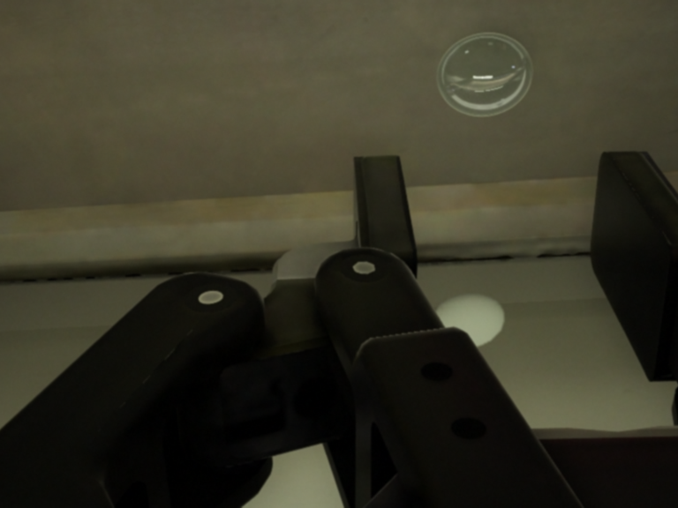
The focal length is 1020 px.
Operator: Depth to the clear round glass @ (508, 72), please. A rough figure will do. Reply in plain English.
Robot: I'd estimate 0.20 m.
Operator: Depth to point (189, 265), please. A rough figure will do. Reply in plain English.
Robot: I'd estimate 0.23 m.
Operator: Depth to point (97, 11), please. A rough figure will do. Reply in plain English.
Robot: I'd estimate 0.19 m.
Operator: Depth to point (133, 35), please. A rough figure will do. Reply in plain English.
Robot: I'd estimate 0.20 m.
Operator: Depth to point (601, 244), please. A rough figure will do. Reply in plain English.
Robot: I'd estimate 0.17 m.
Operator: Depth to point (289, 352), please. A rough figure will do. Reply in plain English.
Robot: I'd estimate 0.12 m.
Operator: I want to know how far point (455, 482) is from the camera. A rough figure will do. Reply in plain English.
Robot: Somewhere near 0.08 m.
